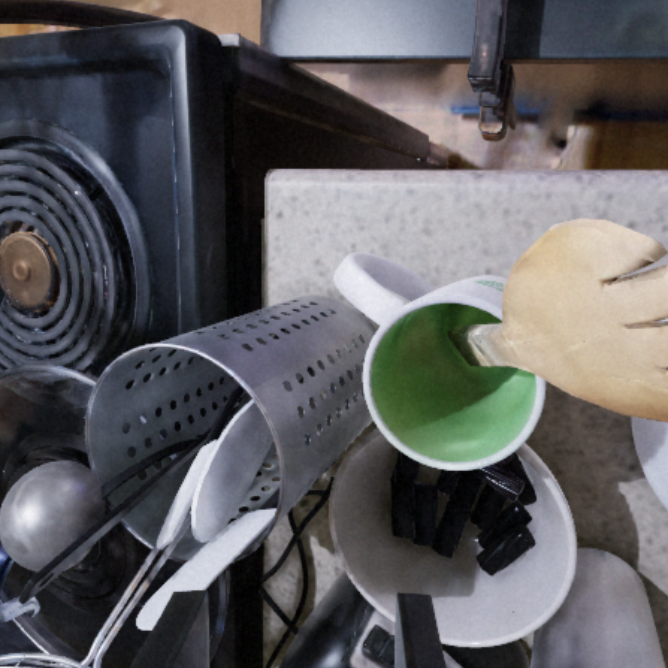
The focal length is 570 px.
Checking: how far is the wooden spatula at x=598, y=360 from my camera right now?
16.3cm
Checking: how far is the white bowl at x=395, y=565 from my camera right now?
40.9cm
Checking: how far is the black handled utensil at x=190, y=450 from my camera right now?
34.0cm
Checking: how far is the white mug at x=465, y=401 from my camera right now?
34.2cm
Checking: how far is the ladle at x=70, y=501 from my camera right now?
29.3cm
